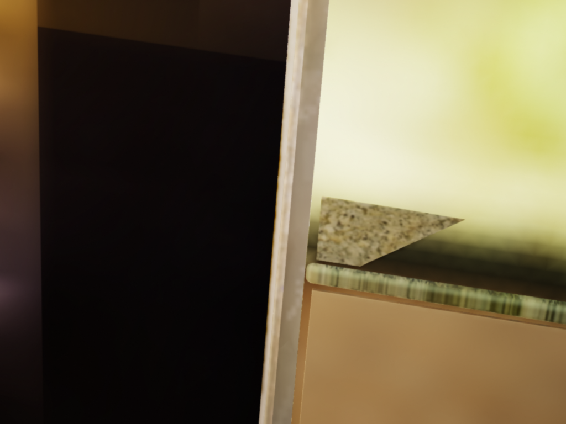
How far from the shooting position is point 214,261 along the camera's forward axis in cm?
286.0

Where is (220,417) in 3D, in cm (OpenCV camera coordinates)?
(-11.2, 36.8, 304.4)

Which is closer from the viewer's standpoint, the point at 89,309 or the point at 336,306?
the point at 336,306

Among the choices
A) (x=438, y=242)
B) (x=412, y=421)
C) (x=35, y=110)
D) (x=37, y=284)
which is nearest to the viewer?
(x=438, y=242)

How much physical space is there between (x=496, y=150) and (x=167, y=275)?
0.97m

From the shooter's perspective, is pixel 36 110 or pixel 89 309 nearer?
pixel 36 110

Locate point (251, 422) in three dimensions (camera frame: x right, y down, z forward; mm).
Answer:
(-57, 375, 3037)

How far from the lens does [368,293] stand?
2203 millimetres

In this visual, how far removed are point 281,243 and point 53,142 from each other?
0.41 meters

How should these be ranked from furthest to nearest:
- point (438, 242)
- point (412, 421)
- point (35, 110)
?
point (35, 110)
point (412, 421)
point (438, 242)

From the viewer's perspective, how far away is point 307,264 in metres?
2.19

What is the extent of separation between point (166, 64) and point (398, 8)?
0.76m

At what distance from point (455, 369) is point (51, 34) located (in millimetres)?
882

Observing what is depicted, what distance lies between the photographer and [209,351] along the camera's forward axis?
2966 mm

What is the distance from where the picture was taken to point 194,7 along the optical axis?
2.61 meters

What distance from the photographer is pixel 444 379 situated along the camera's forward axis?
2.25 meters

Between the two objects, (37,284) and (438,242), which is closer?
(438,242)

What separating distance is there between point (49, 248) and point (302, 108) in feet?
1.64

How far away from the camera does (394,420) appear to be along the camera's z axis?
230.3 centimetres

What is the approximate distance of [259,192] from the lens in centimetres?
276.9

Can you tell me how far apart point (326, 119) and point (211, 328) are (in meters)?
0.94

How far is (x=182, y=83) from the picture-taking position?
2.68 metres

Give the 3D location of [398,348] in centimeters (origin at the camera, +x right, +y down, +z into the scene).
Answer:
(15.1, 17.9, 223.6)
